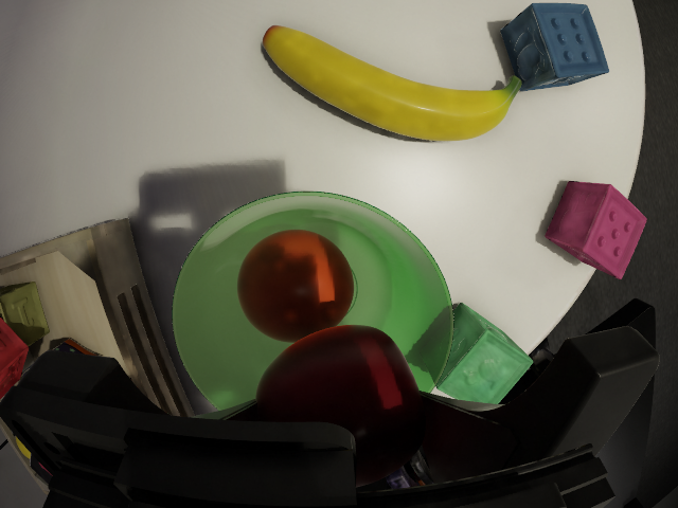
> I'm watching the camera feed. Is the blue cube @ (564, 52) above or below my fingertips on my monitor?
In the shot, the blue cube @ (564, 52) is above the fingertips.
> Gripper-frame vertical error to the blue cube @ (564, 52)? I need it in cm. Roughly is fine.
Go 18 cm up.
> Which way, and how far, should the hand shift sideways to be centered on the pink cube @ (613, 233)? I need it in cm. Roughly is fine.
20 cm to the right or so.
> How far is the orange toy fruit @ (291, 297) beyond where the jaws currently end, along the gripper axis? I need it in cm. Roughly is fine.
5 cm forward.
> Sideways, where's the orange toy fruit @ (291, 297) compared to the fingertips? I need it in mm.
Estimate: 22 mm to the left.
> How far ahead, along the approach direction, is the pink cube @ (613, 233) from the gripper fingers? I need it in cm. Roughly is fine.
Looks like 7 cm.
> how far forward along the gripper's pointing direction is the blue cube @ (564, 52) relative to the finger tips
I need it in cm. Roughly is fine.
Estimated 10 cm.
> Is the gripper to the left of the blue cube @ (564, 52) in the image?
Yes
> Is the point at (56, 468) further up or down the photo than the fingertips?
The point at (56, 468) is further down in the photo.
